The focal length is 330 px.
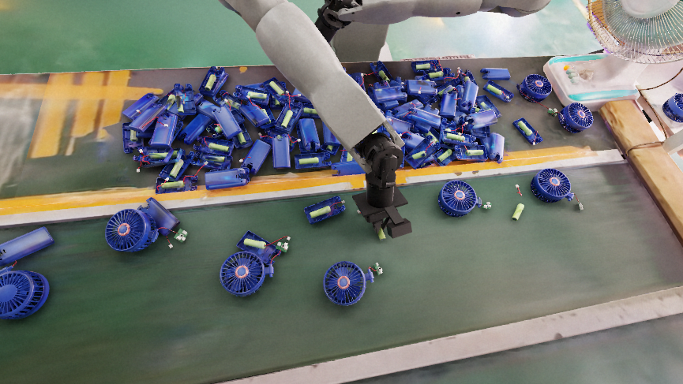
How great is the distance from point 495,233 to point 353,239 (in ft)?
1.16

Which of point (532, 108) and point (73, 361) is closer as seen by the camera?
point (73, 361)

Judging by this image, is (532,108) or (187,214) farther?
(532,108)

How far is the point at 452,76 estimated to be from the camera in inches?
39.58

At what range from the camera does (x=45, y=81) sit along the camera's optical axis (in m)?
0.90

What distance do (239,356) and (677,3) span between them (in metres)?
1.22

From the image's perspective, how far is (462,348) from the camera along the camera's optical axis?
2.230 feet

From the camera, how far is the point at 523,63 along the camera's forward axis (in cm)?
110.1

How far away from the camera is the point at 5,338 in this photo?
25.25 inches

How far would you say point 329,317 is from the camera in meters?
0.70

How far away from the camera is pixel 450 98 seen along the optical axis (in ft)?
3.14

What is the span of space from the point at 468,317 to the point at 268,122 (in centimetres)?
67.2

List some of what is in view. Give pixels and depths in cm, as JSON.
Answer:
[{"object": "blue casing", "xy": [275, 86], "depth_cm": 92.2}, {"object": "blue fan", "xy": [247, 276], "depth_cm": 69.2}]

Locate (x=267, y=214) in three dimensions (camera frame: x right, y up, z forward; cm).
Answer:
(-17.1, -5.1, 78.7)

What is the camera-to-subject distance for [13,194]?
2.514 ft

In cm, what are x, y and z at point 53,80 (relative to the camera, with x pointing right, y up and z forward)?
(-75.6, 29.6, 90.3)

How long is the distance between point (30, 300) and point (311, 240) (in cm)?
52.4

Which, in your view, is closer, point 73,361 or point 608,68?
point 73,361
